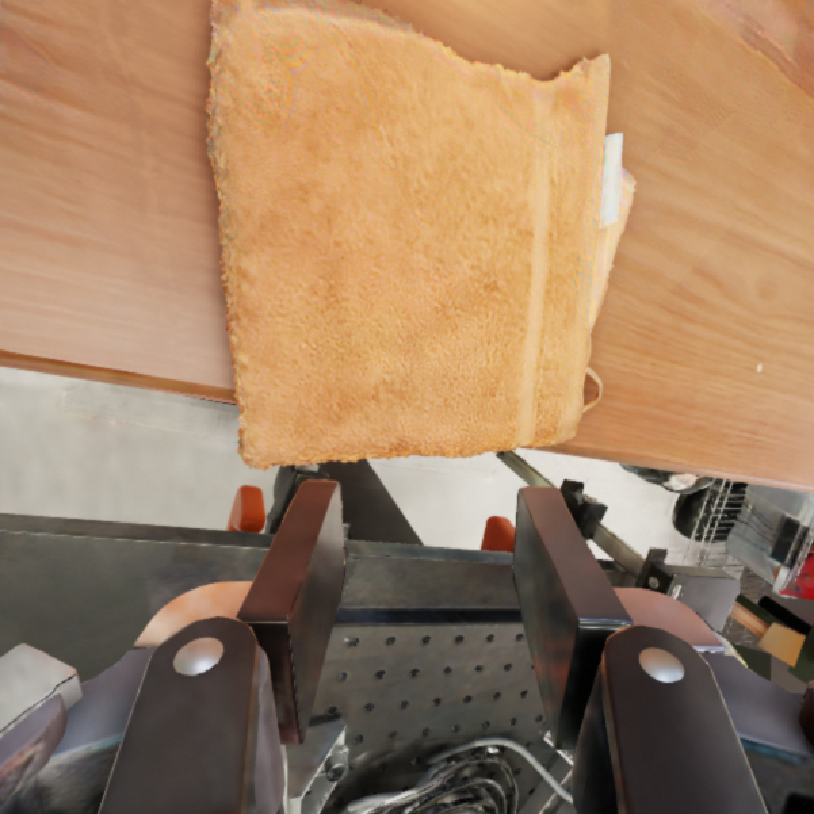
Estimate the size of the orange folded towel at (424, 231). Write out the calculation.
Actual span ≈ 18.1 cm
Opposite edges: (410, 23), (441, 456)
Apparent span = sqrt((441 - 410)^2 + (456 - 23)^2) = 434 px
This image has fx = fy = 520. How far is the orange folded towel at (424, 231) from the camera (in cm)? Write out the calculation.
Depth = focal length * actual span / apparent span = 520 * 18.1 / 434 = 21.7 cm
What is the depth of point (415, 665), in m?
0.342
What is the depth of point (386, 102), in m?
0.200
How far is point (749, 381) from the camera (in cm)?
33.7
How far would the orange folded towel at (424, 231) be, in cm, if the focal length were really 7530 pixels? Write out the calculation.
Depth = focal length * actual span / apparent span = 7530 * 18.1 / 434 = 314.0 cm
